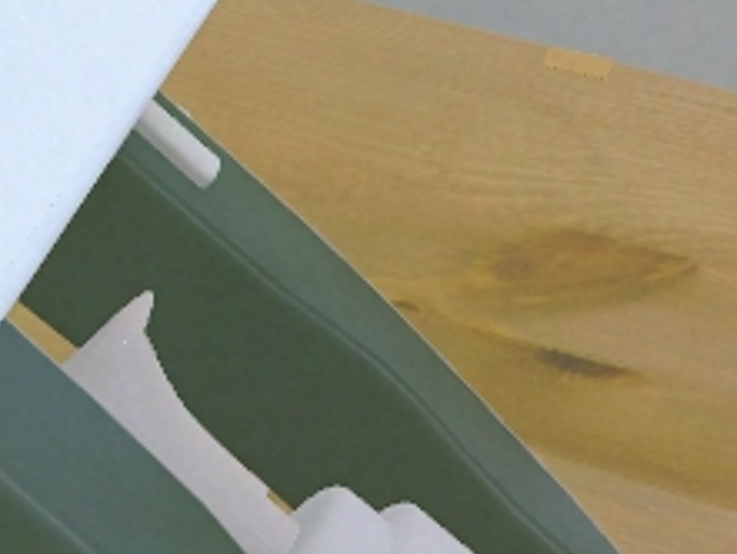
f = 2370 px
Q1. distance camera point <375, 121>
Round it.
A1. 69 centimeters.

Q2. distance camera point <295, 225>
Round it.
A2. 28 centimeters.

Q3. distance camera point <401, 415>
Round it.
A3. 28 centimeters.

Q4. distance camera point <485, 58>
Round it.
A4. 71 centimeters.

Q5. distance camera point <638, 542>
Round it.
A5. 57 centimeters.

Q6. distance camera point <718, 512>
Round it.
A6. 57 centimeters.

